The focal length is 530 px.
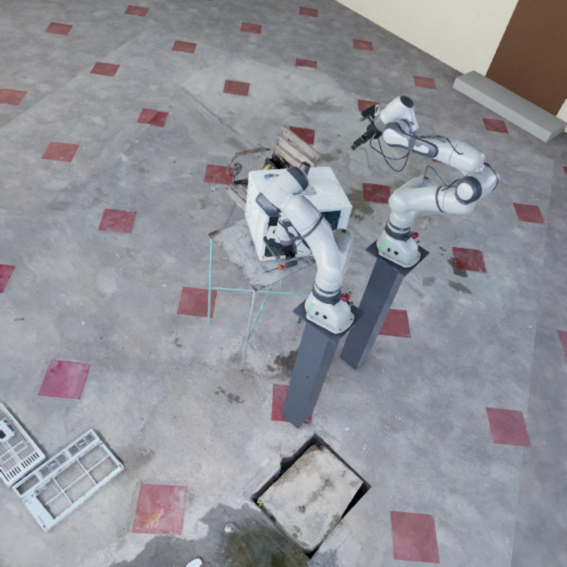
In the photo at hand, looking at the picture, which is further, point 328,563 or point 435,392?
point 435,392

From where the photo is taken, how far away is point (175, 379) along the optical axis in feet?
10.367

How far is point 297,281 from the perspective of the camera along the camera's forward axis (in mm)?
3785

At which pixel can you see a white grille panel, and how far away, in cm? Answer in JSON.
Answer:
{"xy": [25, 445], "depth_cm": 276.6}

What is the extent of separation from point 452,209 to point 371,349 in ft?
4.785

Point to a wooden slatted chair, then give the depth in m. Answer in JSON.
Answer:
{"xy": [292, 149], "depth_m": 3.650}

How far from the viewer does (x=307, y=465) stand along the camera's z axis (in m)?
2.934

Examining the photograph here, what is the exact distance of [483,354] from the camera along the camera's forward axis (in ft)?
11.670

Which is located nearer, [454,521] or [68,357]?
[454,521]

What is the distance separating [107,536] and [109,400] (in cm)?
73.4

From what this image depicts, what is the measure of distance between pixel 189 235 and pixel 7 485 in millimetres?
1993

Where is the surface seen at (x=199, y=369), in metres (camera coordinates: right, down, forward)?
(-0.506, 0.522, 3.222)

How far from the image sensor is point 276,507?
276.8 cm

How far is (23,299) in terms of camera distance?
3.389 m

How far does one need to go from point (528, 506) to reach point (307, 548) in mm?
1253

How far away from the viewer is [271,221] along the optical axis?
2.578m

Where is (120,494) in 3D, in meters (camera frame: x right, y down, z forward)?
(-0.823, 1.069, 2.696)

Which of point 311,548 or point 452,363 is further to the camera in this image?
point 452,363

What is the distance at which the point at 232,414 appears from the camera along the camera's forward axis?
10.022ft
